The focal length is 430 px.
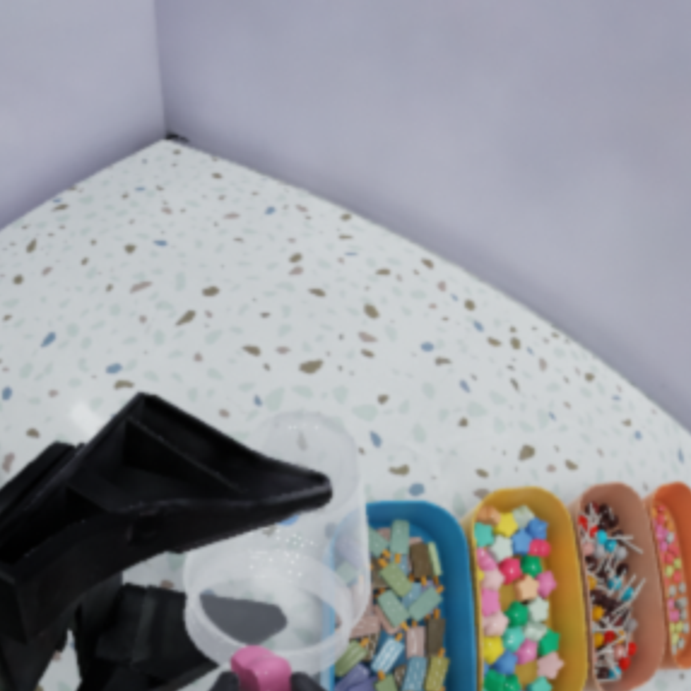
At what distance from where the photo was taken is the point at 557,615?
28.4 cm

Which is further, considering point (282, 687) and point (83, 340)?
point (83, 340)

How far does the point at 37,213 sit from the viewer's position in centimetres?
48.5

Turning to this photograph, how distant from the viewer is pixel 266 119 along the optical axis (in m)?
0.578

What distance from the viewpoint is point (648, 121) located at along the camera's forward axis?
332mm

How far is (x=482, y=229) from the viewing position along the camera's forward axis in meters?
0.528

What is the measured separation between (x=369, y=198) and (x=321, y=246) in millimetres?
129

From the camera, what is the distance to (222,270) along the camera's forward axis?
18.19 inches

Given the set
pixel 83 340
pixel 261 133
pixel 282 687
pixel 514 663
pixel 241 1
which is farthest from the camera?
pixel 261 133

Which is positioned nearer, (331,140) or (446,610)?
(446,610)

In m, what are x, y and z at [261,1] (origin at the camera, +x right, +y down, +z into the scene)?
(-0.079, -0.466, 0.443)

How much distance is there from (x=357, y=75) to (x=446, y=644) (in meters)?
0.594

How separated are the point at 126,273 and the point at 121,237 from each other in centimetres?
7.4

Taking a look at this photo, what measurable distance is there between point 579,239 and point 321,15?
1.340ft

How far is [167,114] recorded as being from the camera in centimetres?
65.6

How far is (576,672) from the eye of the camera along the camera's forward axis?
236 mm

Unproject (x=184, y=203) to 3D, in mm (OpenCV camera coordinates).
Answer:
(-213, -199, 535)
